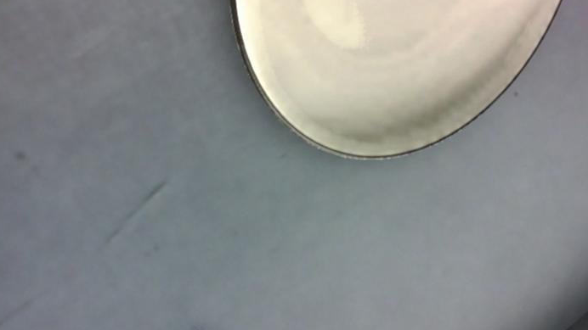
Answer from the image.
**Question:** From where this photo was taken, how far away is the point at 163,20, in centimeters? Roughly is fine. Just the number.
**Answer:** 28

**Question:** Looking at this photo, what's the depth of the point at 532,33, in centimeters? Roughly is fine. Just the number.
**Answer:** 35

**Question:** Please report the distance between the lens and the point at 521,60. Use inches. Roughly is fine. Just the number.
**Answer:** 14

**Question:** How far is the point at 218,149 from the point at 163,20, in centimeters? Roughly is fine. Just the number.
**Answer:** 6

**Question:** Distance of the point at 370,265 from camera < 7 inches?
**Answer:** No.

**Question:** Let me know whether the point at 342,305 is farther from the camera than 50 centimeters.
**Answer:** No.

